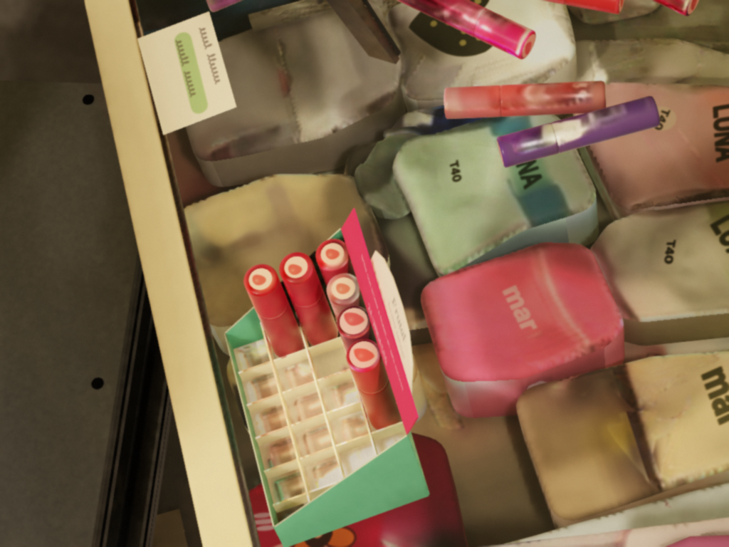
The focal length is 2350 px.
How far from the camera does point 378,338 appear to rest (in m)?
1.12

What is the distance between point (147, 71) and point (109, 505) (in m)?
0.55

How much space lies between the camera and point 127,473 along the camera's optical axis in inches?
74.52

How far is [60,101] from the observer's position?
1.88m

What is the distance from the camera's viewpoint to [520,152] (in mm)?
1241

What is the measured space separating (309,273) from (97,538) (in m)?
0.64

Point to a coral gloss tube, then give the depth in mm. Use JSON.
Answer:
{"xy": [549, 95], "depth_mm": 1250}

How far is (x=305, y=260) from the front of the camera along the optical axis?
1150mm

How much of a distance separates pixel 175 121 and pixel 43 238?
0.56m

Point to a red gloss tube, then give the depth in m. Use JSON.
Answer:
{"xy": [319, 329], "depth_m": 1.200}

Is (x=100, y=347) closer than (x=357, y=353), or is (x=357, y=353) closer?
(x=357, y=353)

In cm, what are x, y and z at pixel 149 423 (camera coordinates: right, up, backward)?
(-17.4, -12.1, -190.0)

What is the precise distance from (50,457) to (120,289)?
14.3cm

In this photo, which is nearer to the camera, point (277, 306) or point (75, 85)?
point (277, 306)

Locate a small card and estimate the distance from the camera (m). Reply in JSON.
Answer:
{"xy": [196, 62], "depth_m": 1.304}

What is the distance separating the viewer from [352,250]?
1.14m

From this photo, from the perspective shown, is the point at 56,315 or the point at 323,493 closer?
the point at 323,493

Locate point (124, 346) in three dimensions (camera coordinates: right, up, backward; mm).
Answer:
(-183, -56, -1789)

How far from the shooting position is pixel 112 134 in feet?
6.10

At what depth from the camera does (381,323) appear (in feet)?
3.65
